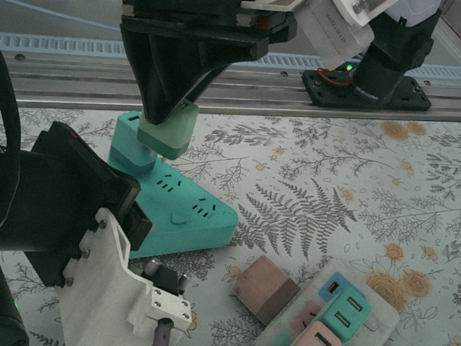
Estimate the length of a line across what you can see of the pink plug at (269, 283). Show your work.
Actual size ≈ 4.5 cm
Opposite edges: (247, 306), (283, 270)
Apparent size = √((283 - 247)² + (306 - 270)²) = 51 px
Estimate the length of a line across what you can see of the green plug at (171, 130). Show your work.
Actual size ≈ 4.4 cm
Opposite edges: (139, 121), (191, 136)
Apparent size = √((191 - 139)² + (136 - 121)²) = 54 px
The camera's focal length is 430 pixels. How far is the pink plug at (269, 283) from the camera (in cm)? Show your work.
Depth = focal length × actual size / apparent size = 430 × 4.5 / 51 = 37.9 cm
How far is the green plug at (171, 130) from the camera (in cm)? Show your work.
Depth = focal length × actual size / apparent size = 430 × 4.4 / 54 = 35.0 cm
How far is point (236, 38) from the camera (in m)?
0.262
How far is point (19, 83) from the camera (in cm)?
50.5
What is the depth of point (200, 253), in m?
0.414
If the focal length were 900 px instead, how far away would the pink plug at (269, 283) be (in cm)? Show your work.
Depth = focal length × actual size / apparent size = 900 × 4.5 / 51 = 79.4 cm
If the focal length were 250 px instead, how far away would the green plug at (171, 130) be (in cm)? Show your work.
Depth = focal length × actual size / apparent size = 250 × 4.4 / 54 = 20.4 cm
